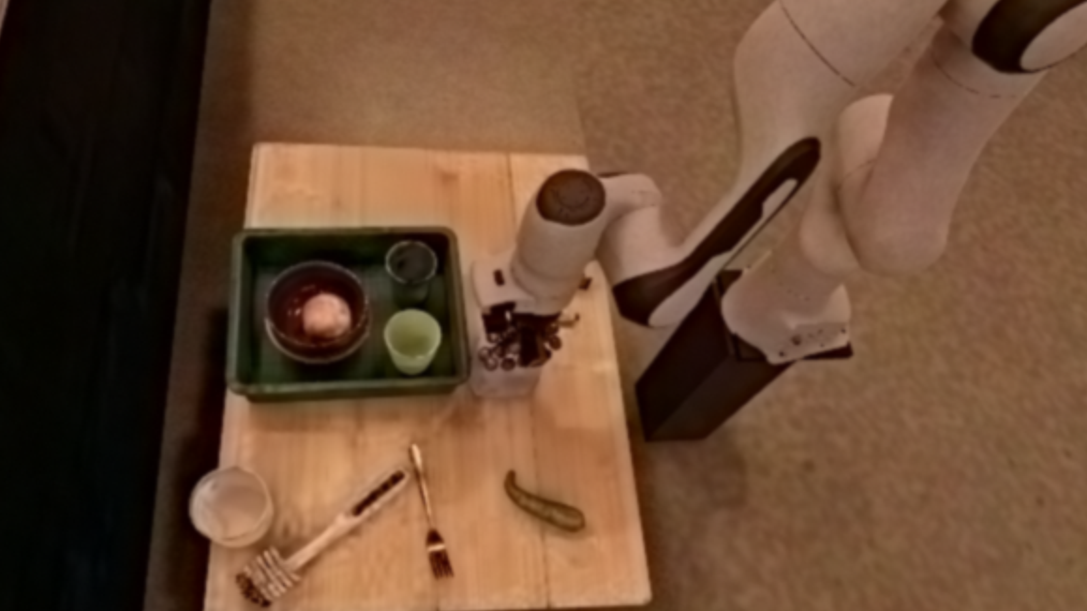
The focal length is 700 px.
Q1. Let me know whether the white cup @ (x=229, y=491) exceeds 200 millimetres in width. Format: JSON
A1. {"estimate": false}

